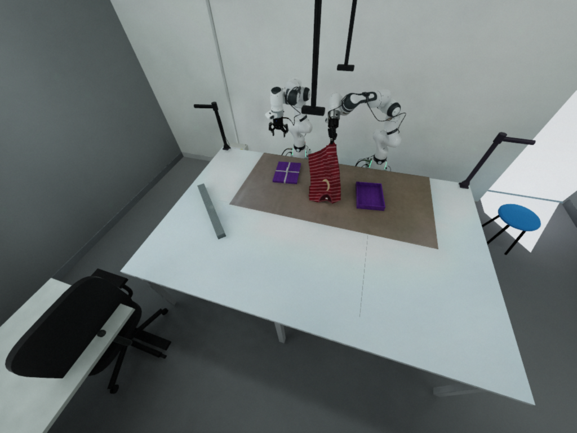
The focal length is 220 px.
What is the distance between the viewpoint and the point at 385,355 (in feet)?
3.71

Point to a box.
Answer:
(373, 195)

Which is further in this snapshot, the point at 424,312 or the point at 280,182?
the point at 280,182

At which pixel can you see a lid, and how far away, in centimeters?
(283, 169), 213.7 centimeters

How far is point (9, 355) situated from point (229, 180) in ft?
5.22

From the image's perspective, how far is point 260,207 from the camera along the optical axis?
1845 millimetres

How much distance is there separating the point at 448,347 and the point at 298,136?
6.488 ft

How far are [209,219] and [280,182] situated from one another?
69.1cm

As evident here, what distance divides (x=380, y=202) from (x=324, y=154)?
2.009 feet

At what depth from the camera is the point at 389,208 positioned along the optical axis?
178.9 cm

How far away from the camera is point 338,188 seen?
1767 millimetres

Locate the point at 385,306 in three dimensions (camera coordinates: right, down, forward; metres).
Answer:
(0.557, 0.521, 1.288)

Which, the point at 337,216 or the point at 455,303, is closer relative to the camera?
the point at 455,303

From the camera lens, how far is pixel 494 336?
117.0cm

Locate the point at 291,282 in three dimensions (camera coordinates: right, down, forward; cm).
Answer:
(1.9, 41.3, 140.7)

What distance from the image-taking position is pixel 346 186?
197.4 centimetres

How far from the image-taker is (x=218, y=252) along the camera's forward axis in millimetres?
1571

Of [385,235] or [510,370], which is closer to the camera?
[510,370]

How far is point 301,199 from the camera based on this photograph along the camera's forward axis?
74.23 inches
